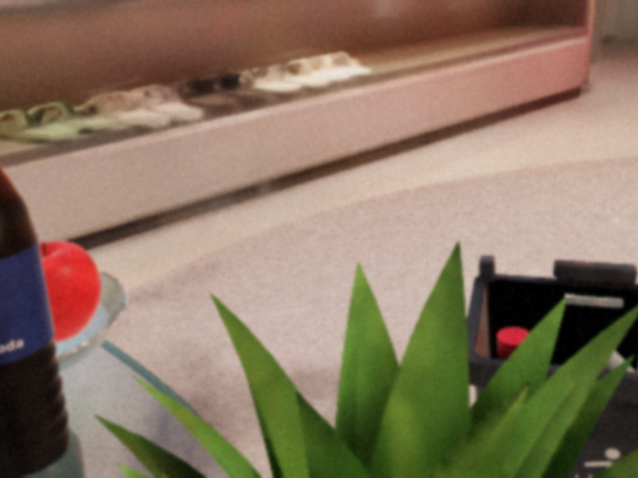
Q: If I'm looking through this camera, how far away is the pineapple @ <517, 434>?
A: Estimated at 12.0 cm.
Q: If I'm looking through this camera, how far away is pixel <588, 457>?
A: Estimated at 72.1 cm.
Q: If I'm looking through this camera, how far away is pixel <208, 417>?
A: Estimated at 123.7 cm.
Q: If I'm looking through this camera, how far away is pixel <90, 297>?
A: Estimated at 62.8 cm.
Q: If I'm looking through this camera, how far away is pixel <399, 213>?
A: Estimated at 205.3 cm.
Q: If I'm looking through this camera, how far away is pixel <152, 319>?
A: Estimated at 155.6 cm.
